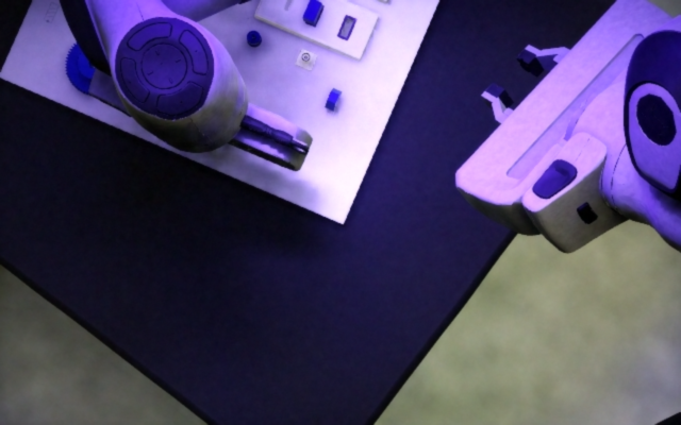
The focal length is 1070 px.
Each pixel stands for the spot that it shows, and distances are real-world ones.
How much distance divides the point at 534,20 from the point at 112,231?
0.484 meters

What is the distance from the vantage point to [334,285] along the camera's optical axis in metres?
1.085

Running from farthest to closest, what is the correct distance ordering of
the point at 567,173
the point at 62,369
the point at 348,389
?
the point at 62,369 > the point at 348,389 > the point at 567,173

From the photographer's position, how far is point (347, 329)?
1.082 metres

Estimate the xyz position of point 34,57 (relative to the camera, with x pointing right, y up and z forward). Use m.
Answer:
(-0.313, 0.158, 1.088)

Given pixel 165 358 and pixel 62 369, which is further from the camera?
pixel 62 369

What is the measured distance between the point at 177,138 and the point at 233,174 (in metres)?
0.281

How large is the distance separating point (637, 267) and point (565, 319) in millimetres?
154

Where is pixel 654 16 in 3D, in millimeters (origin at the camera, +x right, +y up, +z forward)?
(231, 144, 783)

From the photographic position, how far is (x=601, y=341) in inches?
71.81

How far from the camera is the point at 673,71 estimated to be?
607mm

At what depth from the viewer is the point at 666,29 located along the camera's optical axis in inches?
24.40

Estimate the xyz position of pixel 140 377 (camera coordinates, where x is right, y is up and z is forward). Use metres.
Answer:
(-0.341, -0.283, 1.822)

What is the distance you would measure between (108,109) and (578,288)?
101.1cm

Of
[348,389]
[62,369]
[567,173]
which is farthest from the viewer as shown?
[62,369]

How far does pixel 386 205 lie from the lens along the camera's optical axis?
3.569 ft

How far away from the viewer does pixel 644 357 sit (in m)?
1.823

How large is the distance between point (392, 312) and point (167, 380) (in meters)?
0.238

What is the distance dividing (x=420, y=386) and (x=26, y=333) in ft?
2.238

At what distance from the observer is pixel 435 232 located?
1086mm

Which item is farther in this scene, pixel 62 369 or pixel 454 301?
pixel 62 369

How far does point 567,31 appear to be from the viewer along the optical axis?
109.5 centimetres

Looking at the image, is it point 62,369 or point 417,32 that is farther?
point 62,369
